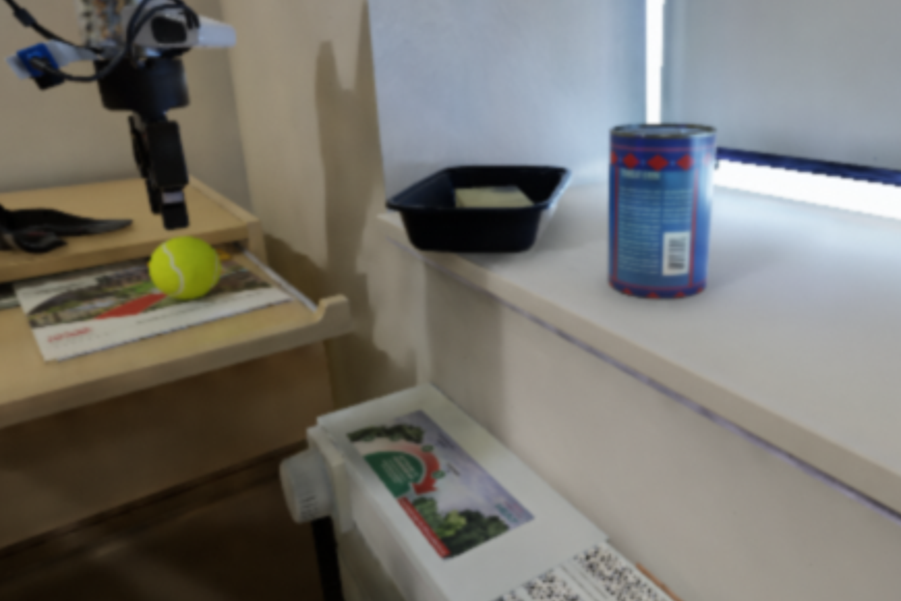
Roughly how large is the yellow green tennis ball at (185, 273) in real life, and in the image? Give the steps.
True size ≈ 6.5 cm
Edge pixels: (185, 236), (185, 297)
Apparent size = 297 - 236 = 61 px
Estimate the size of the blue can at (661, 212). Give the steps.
True size ≈ 13.0 cm
Edge pixels: (660, 300), (663, 124)
Apparent size = sqrt((663 - 660)^2 + (300 - 124)^2) = 176 px
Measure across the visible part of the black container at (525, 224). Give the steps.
True size ≈ 15.5 cm
Edge pixels: (387, 209), (554, 209)
Apparent size = 554 - 387 = 167 px
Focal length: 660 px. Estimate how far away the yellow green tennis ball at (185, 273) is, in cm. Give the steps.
Distance = focal length * true size / apparent size = 660 * 6.5 / 61 = 70.3 cm
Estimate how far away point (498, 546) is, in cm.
47.0
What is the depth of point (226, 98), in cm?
131.2
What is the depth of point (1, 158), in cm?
113.6
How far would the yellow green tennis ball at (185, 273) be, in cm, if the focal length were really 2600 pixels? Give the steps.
Distance = focal length * true size / apparent size = 2600 * 6.5 / 61 = 277.0 cm
